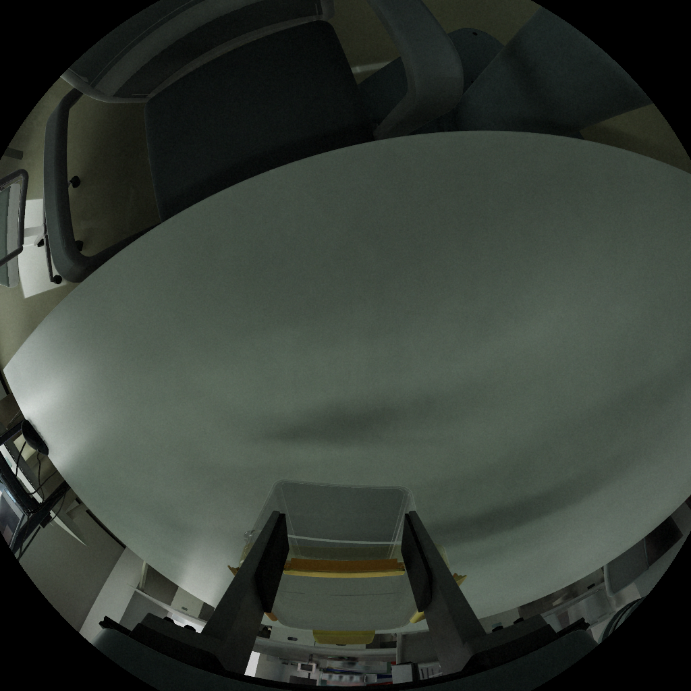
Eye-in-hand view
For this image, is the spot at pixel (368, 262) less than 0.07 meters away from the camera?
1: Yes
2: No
2: No
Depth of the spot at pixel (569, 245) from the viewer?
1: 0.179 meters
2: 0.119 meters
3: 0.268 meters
2: 0.119 meters
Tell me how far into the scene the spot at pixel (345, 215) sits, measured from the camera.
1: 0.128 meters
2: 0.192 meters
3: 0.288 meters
1: 0.128 meters
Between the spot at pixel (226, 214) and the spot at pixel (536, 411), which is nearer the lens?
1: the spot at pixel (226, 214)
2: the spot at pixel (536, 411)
1: the spot at pixel (226, 214)
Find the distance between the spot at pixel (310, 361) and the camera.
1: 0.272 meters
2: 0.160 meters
2: 0.160 meters
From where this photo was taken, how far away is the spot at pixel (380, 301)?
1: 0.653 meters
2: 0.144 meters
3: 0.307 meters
2: 0.144 meters
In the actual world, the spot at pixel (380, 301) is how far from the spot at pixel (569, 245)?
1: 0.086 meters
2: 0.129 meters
2: 0.129 meters
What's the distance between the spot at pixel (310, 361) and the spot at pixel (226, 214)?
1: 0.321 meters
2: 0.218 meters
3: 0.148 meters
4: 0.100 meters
4: 0.100 meters
